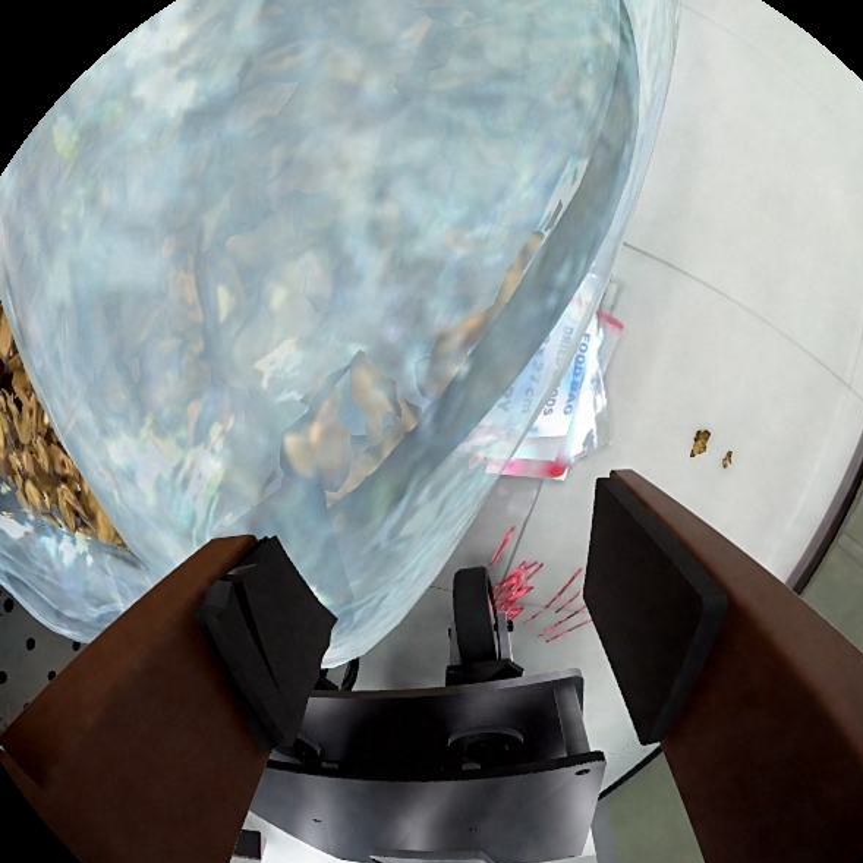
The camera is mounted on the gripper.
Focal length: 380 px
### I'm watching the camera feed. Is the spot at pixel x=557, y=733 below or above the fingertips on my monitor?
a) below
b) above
a) below

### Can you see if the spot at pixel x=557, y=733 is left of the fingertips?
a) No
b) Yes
a) No

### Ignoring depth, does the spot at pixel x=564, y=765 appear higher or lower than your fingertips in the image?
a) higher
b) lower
b) lower

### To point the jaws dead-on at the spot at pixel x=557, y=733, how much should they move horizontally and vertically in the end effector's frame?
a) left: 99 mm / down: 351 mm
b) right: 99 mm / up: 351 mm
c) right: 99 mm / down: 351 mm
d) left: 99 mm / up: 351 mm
c) right: 99 mm / down: 351 mm

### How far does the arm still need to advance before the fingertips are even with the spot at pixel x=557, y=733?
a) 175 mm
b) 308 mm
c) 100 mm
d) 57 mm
a) 175 mm

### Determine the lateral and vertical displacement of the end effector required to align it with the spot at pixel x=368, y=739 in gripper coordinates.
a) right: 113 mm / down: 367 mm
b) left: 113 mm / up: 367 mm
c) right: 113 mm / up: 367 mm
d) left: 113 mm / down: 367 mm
d) left: 113 mm / down: 367 mm

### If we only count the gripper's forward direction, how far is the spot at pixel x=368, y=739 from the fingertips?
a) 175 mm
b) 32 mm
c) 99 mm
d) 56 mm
a) 175 mm

